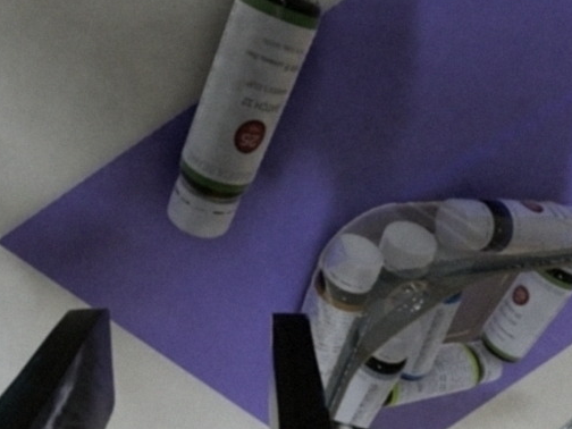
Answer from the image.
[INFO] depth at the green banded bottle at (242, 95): 13 cm
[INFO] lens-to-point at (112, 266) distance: 18 cm
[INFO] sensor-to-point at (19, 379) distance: 7 cm
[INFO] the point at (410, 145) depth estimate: 19 cm
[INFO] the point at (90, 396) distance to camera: 8 cm
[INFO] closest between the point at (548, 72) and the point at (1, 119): the point at (1, 119)
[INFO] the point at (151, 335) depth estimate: 21 cm
